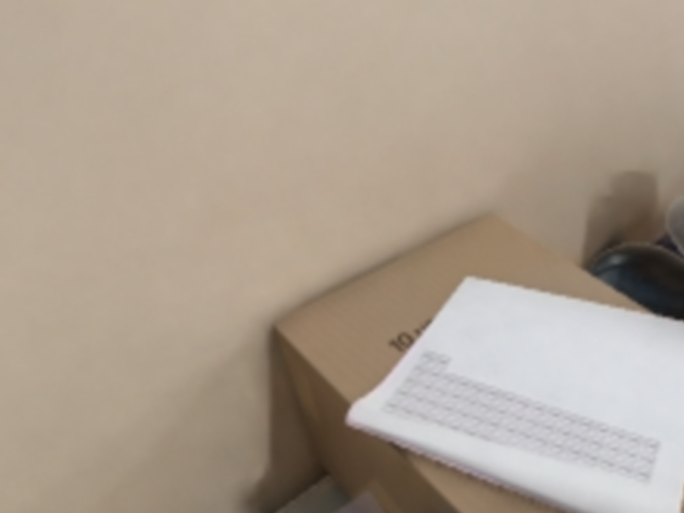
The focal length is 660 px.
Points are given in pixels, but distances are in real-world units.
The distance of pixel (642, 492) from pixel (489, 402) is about eleven centimetres.
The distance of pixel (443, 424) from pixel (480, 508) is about six centimetres.
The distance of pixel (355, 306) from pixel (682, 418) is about twenty-four centimetres.
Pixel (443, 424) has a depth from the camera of thirty-eight centimetres.
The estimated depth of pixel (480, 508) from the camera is thirty-four centimetres.
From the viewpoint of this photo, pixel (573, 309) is forty-four centimetres away.
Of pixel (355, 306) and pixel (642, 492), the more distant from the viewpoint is pixel (355, 306).
